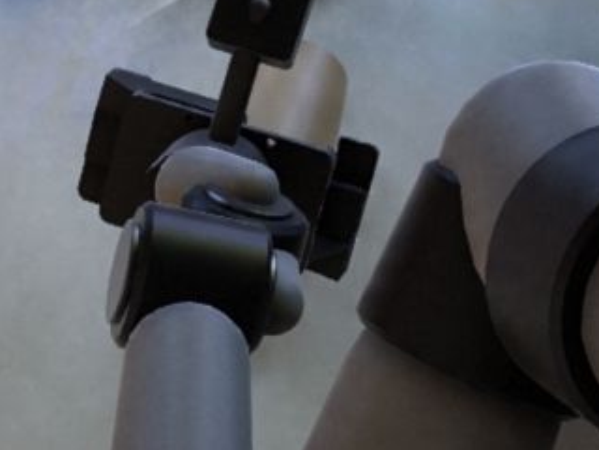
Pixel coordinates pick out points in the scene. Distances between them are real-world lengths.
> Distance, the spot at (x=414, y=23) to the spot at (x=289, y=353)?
Just about 0.22 m.
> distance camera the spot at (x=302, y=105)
Estimated at 1.76 m.
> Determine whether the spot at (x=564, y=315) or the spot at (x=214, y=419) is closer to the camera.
Looks like the spot at (x=564, y=315).
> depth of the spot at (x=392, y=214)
Its depth is about 1.80 m.
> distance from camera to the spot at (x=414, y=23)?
Somewhere near 1.87 m.
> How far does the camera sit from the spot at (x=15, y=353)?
Estimated at 1.73 m.
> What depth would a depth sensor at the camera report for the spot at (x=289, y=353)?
1.75 m from the camera.
